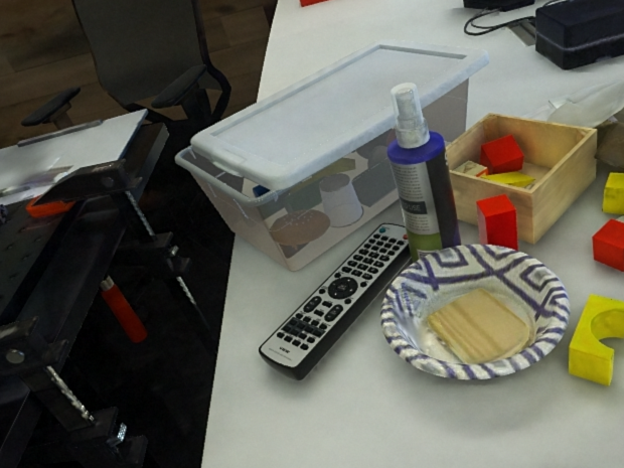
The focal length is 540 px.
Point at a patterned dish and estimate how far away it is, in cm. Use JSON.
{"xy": [495, 276], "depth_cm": 48.7}
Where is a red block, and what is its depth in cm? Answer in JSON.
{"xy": [618, 250], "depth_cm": 46.4}
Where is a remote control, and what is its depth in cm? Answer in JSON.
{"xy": [368, 272], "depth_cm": 52.6}
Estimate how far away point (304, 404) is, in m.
0.45
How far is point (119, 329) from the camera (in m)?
1.79
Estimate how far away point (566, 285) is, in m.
0.48
